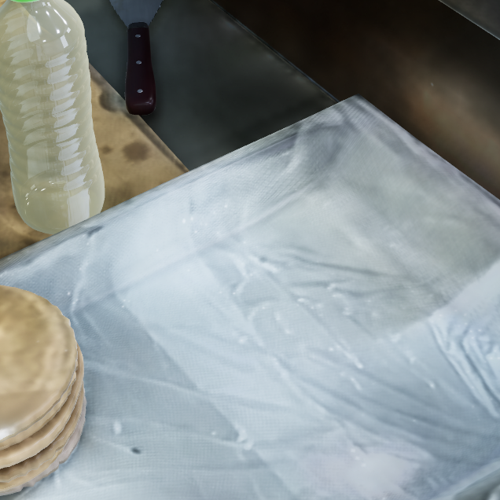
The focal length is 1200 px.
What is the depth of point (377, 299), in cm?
74.9
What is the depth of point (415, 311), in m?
0.74
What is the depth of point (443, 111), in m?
0.80
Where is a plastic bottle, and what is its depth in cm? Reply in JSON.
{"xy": [66, 161], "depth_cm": 77.6}
